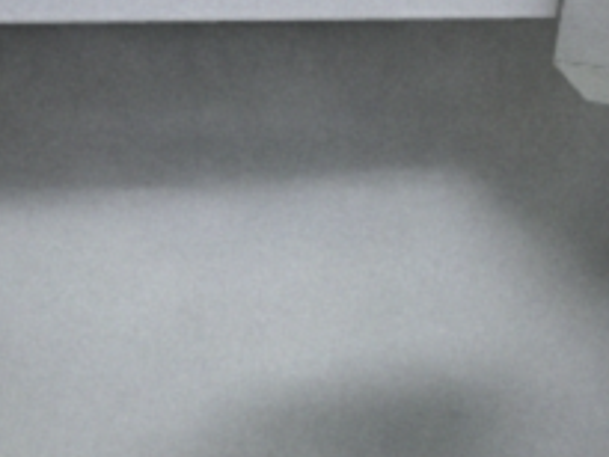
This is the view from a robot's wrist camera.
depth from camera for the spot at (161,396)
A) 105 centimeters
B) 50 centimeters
B
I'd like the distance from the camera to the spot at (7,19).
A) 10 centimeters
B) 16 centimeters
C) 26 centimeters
B
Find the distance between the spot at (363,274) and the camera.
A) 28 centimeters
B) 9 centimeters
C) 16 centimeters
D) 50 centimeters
D
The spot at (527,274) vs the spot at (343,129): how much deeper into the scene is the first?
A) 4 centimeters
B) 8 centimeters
B
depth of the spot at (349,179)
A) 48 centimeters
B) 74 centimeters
A
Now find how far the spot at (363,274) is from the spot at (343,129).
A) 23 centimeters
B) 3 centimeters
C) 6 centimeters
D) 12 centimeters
D
